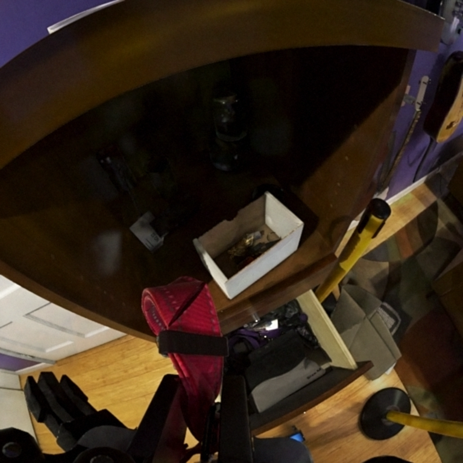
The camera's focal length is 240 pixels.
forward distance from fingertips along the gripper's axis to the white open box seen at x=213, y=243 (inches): 12.4
